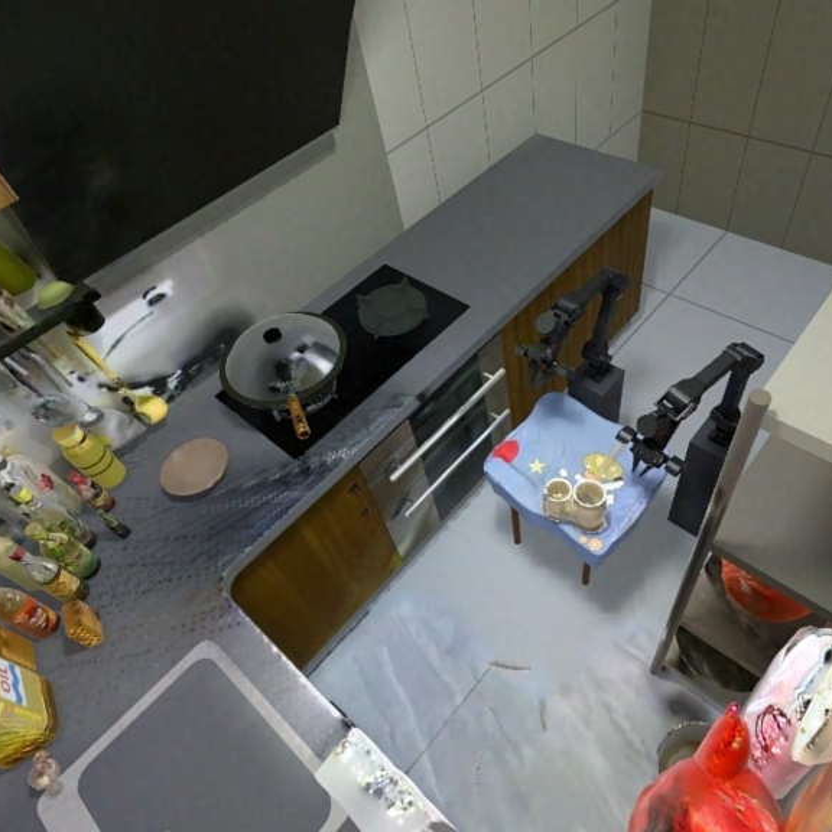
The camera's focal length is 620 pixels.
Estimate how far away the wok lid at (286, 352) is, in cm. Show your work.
Physical span: about 31.8 cm
Edge pixels: (229, 382), (334, 329)
Apparent span = sqrt((334 - 229)^2 + (382 - 329)^2) = 118 px
Distance from the camera = focal length * physical span / apparent span = 620 * 31.8 / 118 = 167.1 cm
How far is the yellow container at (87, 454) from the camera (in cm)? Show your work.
Physical span: about 21.2 cm
Edge pixels: (60, 427), (116, 483)
Apparent span = sqrt((116 - 60)^2 + (483 - 427)^2) = 79 px
Distance from the camera = focal length * physical span / apparent span = 620 * 21.2 / 79 = 166.4 cm
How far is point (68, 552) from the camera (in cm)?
145.2
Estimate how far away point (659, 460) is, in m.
1.554
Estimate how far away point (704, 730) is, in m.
1.670
